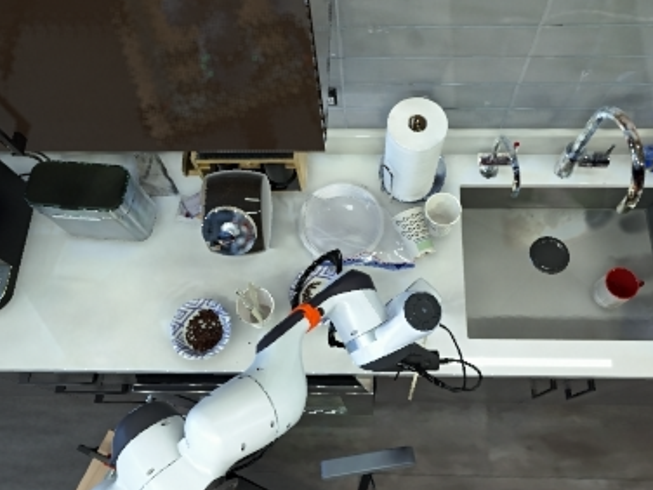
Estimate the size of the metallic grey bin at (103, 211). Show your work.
Physical span: about 31.2 cm
Opposite edges: (24, 195), (155, 205)
Span in pixels = sqrt((155 - 24)^2 + (205 - 195)^2) = 131 px
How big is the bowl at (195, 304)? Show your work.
Physical span: about 14.7 cm
Opposite edges: (200, 299), (200, 359)
Span in pixels = 359 - 299 = 60 px
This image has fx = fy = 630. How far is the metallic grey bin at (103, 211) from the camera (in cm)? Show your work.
Depth = focal length * physical span / span in pixels = 630 * 31.2 / 131 = 150.0 cm
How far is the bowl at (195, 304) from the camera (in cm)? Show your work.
Depth = focal length * physical span / span in pixels = 630 * 14.7 / 60 = 154.3 cm
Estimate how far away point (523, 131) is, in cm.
164.6
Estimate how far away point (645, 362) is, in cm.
151.8
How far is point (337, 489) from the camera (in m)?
2.223
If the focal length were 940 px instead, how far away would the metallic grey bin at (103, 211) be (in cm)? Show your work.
Depth = focal length * physical span / span in pixels = 940 * 31.2 / 131 = 223.9 cm
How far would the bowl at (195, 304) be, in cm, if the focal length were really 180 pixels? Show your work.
Depth = focal length * physical span / span in pixels = 180 * 14.7 / 60 = 44.1 cm
